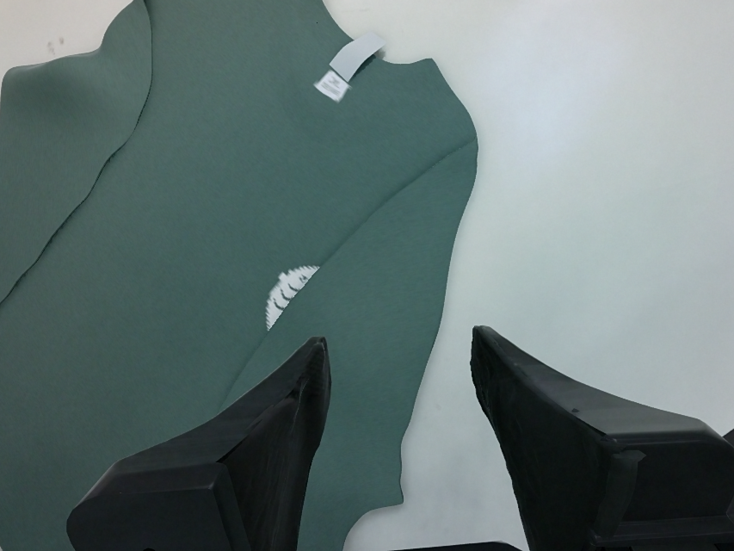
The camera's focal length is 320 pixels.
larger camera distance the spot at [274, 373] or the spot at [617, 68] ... The spot at [617, 68].
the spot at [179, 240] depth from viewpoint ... 12.8 inches.
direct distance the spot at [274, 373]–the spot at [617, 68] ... 11.3 inches.
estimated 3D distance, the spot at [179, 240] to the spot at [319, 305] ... 6.3 inches.
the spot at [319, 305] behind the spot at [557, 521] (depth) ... 8.3 inches.
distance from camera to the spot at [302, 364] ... 3.7 inches.
